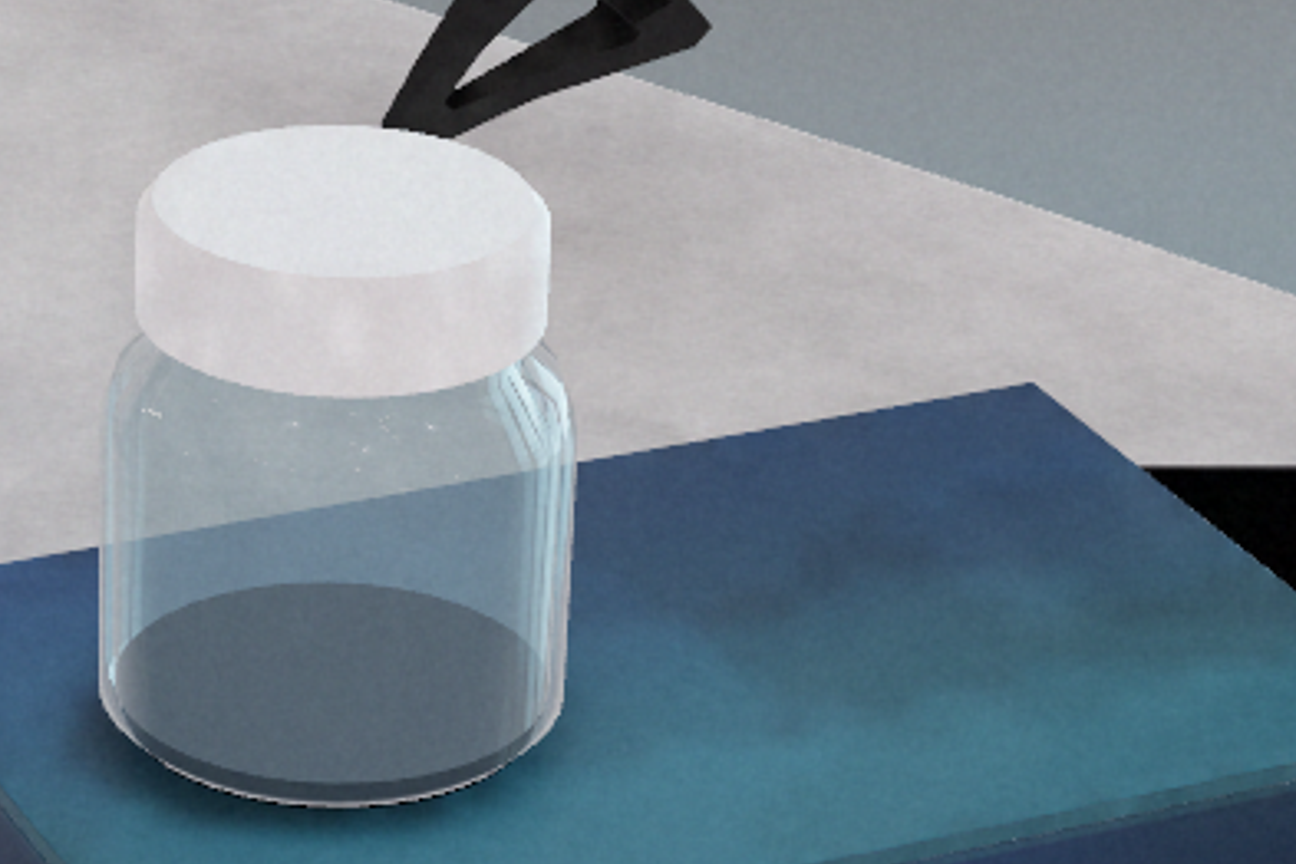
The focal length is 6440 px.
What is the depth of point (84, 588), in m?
1.14
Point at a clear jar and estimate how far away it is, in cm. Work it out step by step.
Position in the image: (364, 634)
Opposite edges: (99, 563), (569, 578)
Size in the image = √((569 − 99)² + (578 − 563)²) = 470 px
Actual size ≈ 7.8 cm
Depth = focal length × actual size ÷ size in the image = 6440 × 7.8 ÷ 470 = 106.9 cm
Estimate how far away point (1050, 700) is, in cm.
112.1
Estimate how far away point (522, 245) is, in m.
1.05
